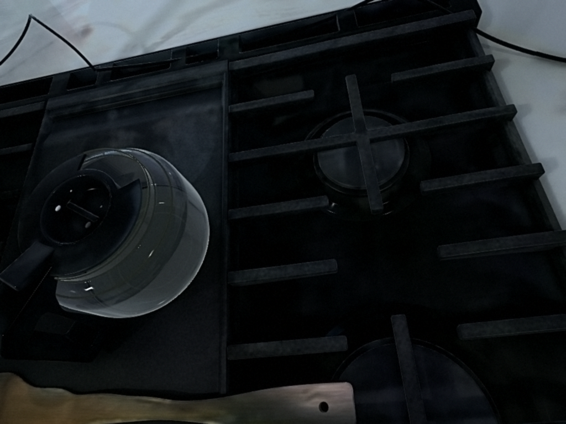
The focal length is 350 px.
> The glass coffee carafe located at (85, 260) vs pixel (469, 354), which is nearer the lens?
Out of the glass coffee carafe located at (85, 260) and pixel (469, 354), closest to the camera is the glass coffee carafe located at (85, 260).
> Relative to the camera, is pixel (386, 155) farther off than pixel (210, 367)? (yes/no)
yes
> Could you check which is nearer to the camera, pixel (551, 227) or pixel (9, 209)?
In this photo, of pixel (551, 227) and pixel (9, 209), the one closer to the camera is pixel (551, 227).
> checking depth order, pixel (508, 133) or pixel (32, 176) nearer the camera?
Checking pixel (508, 133) against pixel (32, 176), the one with less depth is pixel (508, 133).
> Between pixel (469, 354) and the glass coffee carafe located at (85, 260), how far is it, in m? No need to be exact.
The estimated distance from pixel (469, 354) to the glass coffee carafe located at (85, 260) is 0.28 m.
